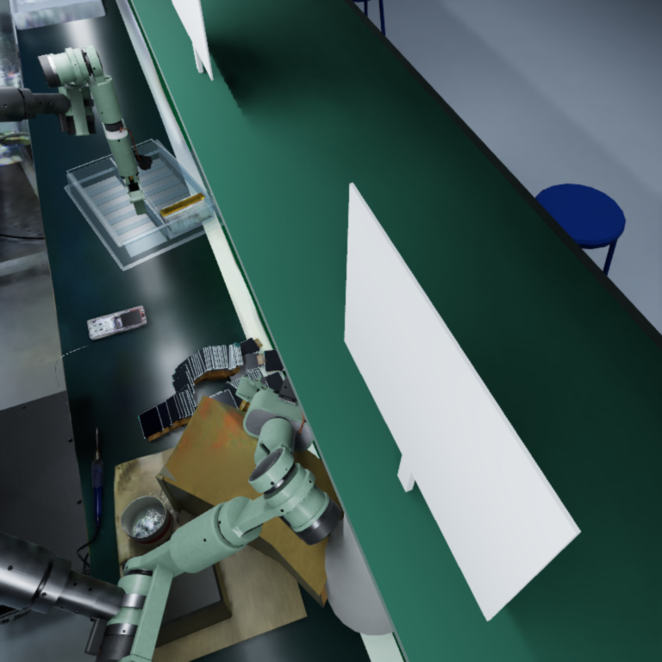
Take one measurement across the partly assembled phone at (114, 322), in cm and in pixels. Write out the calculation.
Actual size ≈ 13.3 cm
Edge pixels: (88, 330), (145, 314)
Apparent size = sqrt((145 - 88)^2 + (330 - 314)^2) = 59 px
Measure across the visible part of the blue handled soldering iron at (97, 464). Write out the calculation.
Actual size ≈ 20.4 cm
Edge pixels: (97, 427), (97, 526)
Apparent size = 526 - 427 = 99 px
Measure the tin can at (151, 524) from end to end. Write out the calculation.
Actual size ≈ 9.3 cm
Edge pixels: (130, 503), (166, 539)
Apparent size = sqrt((166 - 130)^2 + (539 - 503)^2) = 51 px
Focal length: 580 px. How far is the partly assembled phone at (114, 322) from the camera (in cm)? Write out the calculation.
Depth = focal length * actual size / apparent size = 580 * 13.3 / 59 = 130.7 cm
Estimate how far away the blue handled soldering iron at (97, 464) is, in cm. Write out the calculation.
Depth = focal length * actual size / apparent size = 580 * 20.4 / 99 = 119.5 cm
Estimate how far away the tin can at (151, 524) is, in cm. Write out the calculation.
Depth = focal length * actual size / apparent size = 580 * 9.3 / 51 = 105.8 cm
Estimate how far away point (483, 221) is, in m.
0.87
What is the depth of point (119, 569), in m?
1.04
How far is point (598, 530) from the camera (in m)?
0.59
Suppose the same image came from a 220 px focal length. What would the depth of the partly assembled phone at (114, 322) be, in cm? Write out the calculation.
Depth = focal length * actual size / apparent size = 220 * 13.3 / 59 = 49.6 cm
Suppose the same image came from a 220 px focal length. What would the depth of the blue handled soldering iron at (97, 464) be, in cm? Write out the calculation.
Depth = focal length * actual size / apparent size = 220 * 20.4 / 99 = 45.3 cm
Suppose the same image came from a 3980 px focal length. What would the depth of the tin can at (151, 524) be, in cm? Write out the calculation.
Depth = focal length * actual size / apparent size = 3980 * 9.3 / 51 = 725.8 cm
